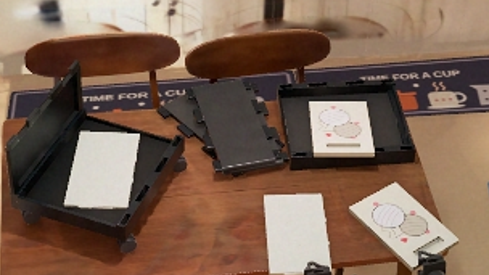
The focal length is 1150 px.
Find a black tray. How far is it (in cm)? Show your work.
Position in the image: (296, 124)
Endpoints: (281, 127), (405, 119)
Size in the image = √((405 − 281)² + (127 − 119)²) = 124 px
True size ≈ 38.0 cm
Distance from the camera = focal length × true size / size in the image = 1150 × 38.0 / 124 = 352.4 cm
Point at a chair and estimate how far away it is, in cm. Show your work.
Position in the image: (98, 47)
Endpoints: (35, 43), (155, 70)
Size in the image = √((155 − 35)² + (70 − 43)²) = 123 px
True size ≈ 36.7 cm
Distance from the camera = focal length × true size / size in the image = 1150 × 36.7 / 123 = 343.1 cm
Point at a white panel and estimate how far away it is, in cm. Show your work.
Position in the image: (304, 219)
Endpoints: (267, 236), (326, 231)
Size in the image = √((326 − 267)² + (236 − 231)²) = 59 px
True size ≈ 16.3 cm
Distance from the camera = focal length × true size / size in the image = 1150 × 16.3 / 59 = 317.7 cm
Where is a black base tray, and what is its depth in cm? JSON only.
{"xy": [52, 184], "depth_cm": 308.5}
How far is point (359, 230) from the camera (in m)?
3.199
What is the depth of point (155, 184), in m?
3.098
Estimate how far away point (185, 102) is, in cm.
349.5
